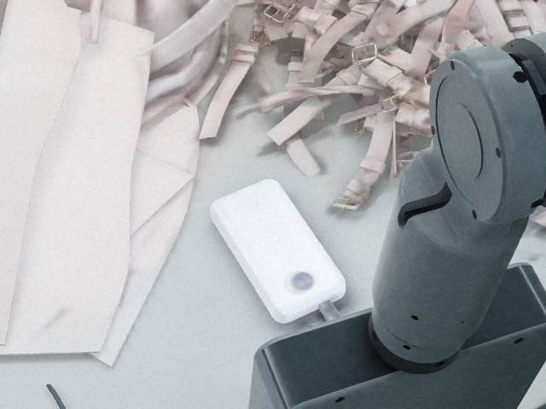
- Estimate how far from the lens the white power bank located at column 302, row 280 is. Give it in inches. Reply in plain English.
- I'd say 40.6 inches.
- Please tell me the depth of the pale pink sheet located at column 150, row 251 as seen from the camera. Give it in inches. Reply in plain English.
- Roughly 42.9 inches.
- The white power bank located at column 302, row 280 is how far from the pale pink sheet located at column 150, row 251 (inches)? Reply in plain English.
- My estimate is 6.1 inches.
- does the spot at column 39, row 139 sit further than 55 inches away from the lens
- no
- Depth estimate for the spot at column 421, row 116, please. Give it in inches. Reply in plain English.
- 43.8 inches or so.
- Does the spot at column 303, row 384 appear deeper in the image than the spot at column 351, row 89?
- no
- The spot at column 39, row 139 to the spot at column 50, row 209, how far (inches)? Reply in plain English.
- About 2.7 inches.
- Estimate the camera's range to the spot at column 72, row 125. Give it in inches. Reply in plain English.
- Estimated at 45.2 inches.
